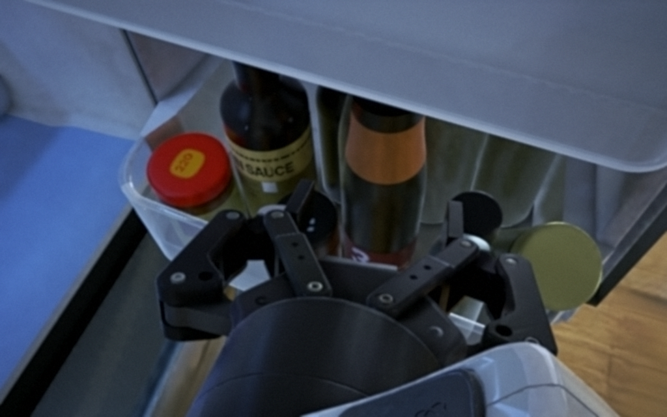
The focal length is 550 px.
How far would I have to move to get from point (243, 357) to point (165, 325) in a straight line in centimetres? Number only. 7.2
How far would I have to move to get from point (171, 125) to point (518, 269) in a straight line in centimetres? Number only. 32.3
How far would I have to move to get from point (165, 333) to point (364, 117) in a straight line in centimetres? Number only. 13.7
